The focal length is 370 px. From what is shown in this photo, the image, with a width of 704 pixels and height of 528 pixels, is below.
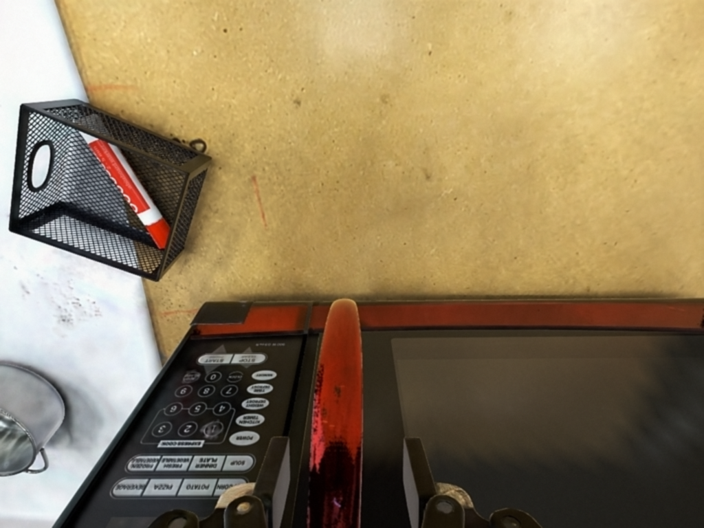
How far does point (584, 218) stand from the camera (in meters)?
0.342

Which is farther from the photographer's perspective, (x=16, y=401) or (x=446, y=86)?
(x=16, y=401)

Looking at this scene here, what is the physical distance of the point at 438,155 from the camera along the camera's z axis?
0.319 m

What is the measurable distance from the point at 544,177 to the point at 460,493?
28.3 cm

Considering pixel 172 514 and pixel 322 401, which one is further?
pixel 322 401

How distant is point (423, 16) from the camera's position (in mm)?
276

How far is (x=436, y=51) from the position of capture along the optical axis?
0.936 feet

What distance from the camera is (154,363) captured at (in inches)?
16.40

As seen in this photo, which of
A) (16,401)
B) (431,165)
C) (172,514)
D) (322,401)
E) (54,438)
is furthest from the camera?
(54,438)

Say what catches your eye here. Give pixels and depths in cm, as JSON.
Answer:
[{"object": "black mesh basket", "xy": [168, 254], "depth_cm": 30.7}]

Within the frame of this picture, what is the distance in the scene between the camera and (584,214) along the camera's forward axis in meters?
0.340

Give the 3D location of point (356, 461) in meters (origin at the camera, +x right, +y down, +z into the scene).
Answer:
(0.002, 0.085, 0.160)

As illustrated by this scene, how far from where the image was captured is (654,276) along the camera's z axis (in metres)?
0.367

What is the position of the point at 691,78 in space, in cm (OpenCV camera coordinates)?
(26.6, -14.5, 29.2)

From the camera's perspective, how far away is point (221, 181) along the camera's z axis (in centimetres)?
33.0

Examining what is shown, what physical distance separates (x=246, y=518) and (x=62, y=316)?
0.392 metres

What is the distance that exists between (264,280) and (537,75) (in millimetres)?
297

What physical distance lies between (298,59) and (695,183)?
0.358m
